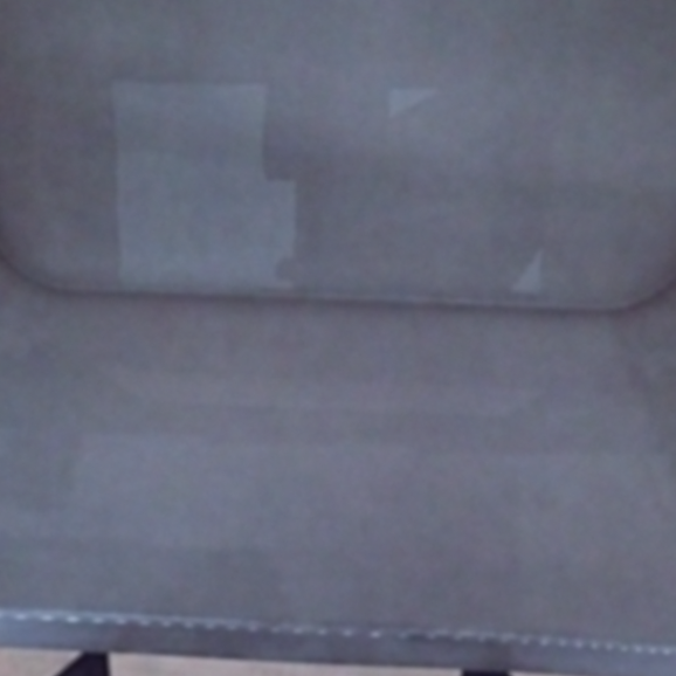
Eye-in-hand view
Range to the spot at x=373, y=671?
It's roughly 168 mm from the lens.
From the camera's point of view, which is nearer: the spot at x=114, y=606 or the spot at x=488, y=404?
The nearer one is the spot at x=114, y=606.
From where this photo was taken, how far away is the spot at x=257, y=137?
I'd say 128 mm.
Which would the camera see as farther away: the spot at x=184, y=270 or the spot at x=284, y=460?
My answer is the spot at x=184, y=270.
